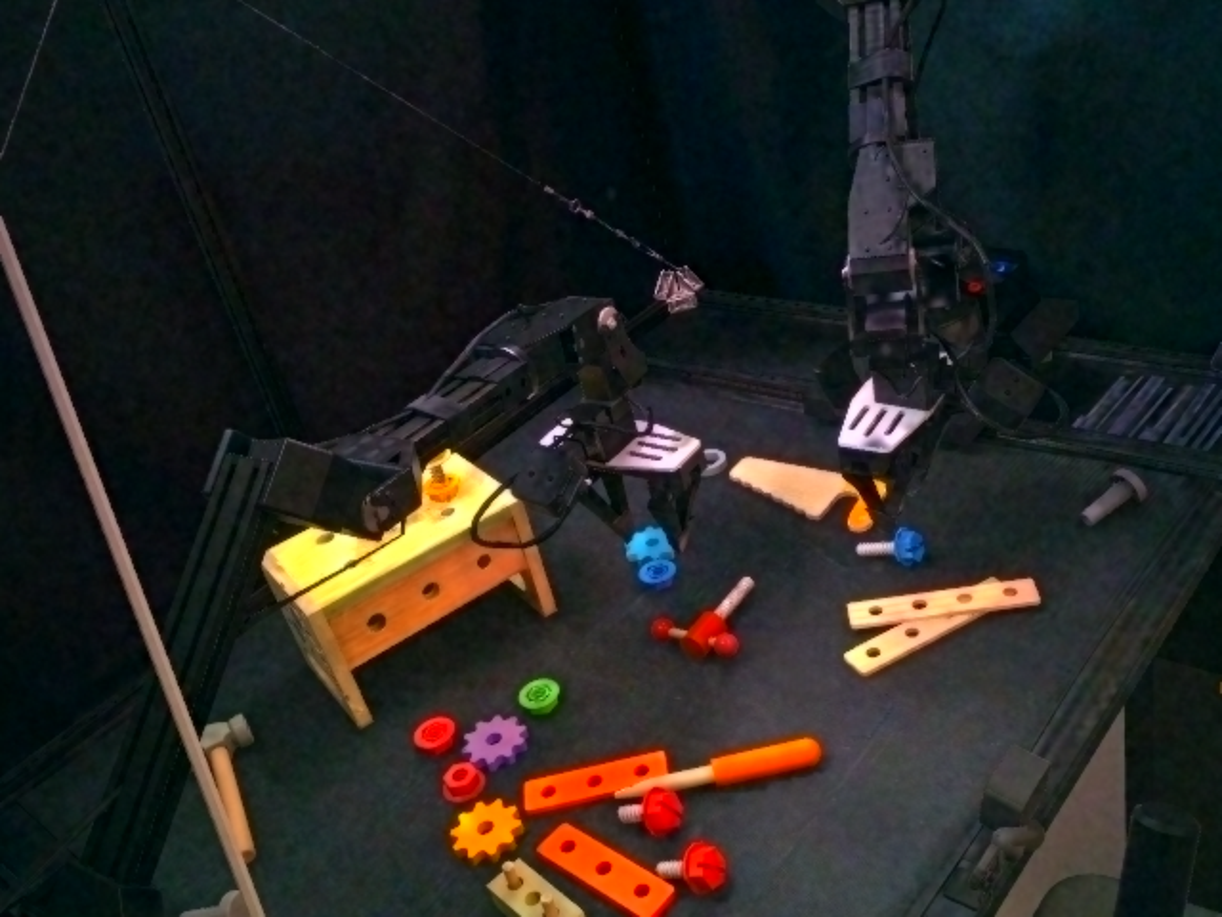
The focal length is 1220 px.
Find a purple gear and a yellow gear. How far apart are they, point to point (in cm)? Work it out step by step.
Purple gear: pixel (497, 755), depth: about 96.0 cm
Yellow gear: pixel (482, 849), depth: about 88.1 cm
Gap in the image plane: about 4.9 cm
Depth gap = 96.0 - 88.1 = 7.9 cm
Straight-line distance = sqrt(gap in the image plane^2 + depth gap^2) = sqrt(4.9^2 + 7.9^2) = 9.3 cm
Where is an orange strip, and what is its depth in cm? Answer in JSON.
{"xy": [583, 858], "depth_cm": 85.7}
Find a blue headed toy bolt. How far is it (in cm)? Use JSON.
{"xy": [905, 551], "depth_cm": 104.3}
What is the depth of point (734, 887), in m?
0.815
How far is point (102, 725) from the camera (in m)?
1.104
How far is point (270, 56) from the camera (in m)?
1.133
